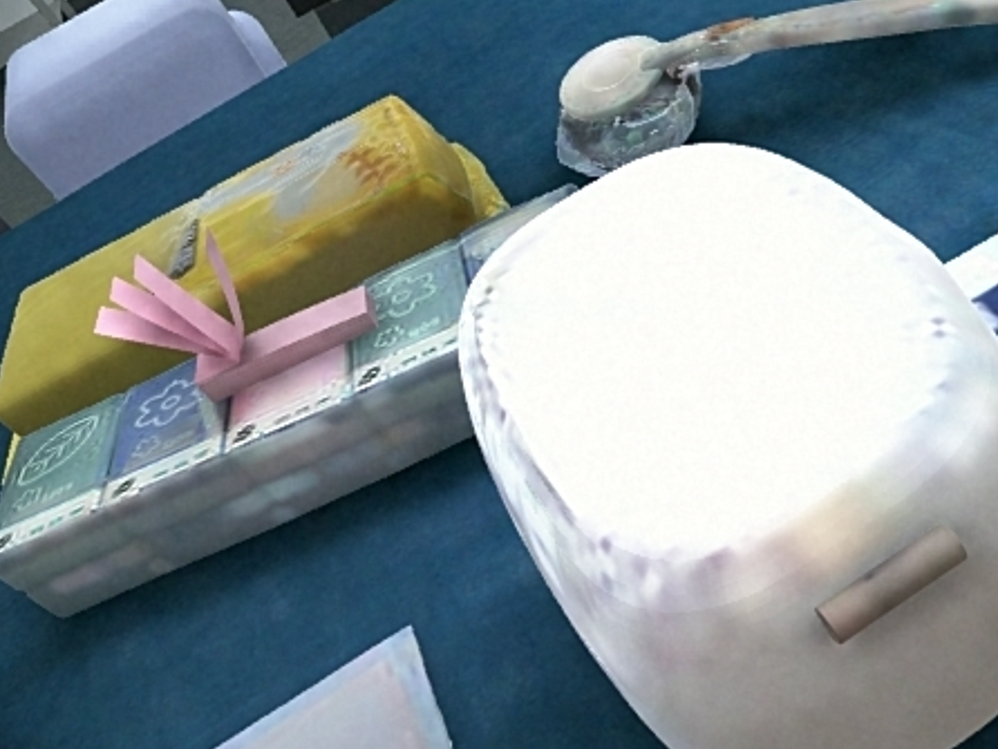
the white rounded container estimated length ... 16.5 cm
the white rounded container width ... 10.4 cm
the white rounded container depth ... 19.1 cm
